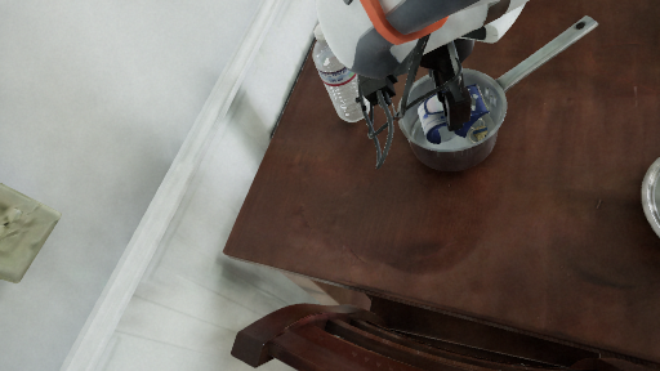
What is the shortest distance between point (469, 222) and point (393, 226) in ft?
0.362

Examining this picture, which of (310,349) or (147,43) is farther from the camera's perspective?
(147,43)

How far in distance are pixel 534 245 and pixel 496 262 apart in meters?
0.054

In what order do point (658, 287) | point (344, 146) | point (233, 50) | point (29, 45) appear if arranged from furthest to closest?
1. point (344, 146)
2. point (233, 50)
3. point (658, 287)
4. point (29, 45)

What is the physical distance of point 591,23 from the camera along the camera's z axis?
56.7cm

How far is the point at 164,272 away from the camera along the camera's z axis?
0.598m

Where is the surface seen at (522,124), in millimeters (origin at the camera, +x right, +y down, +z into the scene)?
(303, -96, 645)

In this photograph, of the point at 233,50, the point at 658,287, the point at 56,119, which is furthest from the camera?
the point at 233,50

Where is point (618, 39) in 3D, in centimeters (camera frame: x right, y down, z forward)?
(46.9, -23.8, 66.7)

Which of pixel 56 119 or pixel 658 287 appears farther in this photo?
pixel 658 287

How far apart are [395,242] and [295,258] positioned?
0.521 ft

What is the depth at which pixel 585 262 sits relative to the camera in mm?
524

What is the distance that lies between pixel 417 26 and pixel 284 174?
0.553m

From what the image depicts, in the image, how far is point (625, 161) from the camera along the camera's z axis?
570mm

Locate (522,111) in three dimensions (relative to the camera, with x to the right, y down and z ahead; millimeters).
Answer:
(308, -119, 656)

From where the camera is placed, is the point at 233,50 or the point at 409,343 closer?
the point at 409,343

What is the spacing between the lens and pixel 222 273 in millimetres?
722

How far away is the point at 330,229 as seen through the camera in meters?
0.656

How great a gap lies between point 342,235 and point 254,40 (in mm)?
357

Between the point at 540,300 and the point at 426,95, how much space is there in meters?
0.306

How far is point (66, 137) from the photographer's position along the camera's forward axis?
1.474 feet

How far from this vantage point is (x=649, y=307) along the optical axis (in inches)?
18.95

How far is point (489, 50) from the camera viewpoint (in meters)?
0.735
